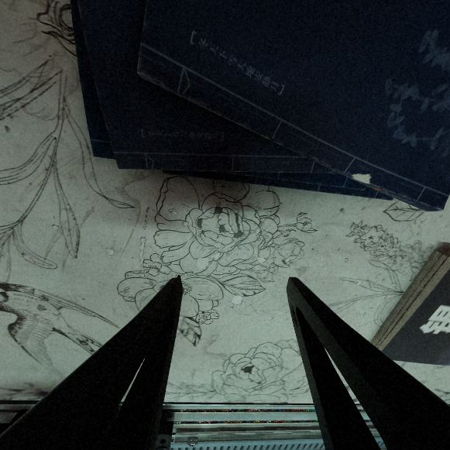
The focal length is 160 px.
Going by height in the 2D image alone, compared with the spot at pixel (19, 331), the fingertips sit higher.
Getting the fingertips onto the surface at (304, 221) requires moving 6.3 centimeters to the right, 1.0 centimeters up and 5.9 centimeters forward.
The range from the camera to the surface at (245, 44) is 6.6 centimeters.
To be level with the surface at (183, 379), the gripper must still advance 0.6 centimeters.
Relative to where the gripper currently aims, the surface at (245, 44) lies 0.2 centimeters to the right and 11.5 centimeters up.
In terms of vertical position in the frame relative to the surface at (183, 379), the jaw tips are further up.
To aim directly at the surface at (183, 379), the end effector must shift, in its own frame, down.
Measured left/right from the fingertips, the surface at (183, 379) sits 5.7 centimeters to the left.
